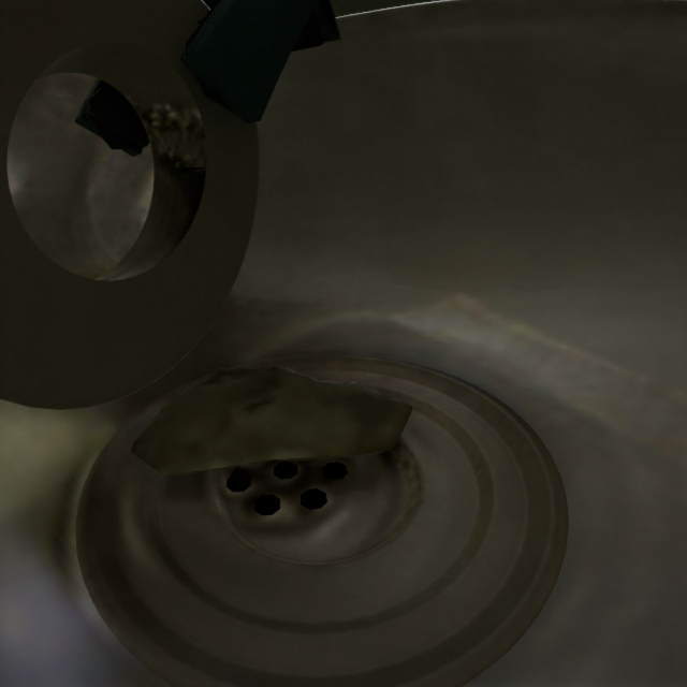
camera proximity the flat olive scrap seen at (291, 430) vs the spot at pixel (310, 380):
The flat olive scrap seen at (291, 430).
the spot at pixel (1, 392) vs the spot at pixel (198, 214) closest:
The spot at pixel (1, 392).
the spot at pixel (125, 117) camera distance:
7 cm.
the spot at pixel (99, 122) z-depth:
6 cm.
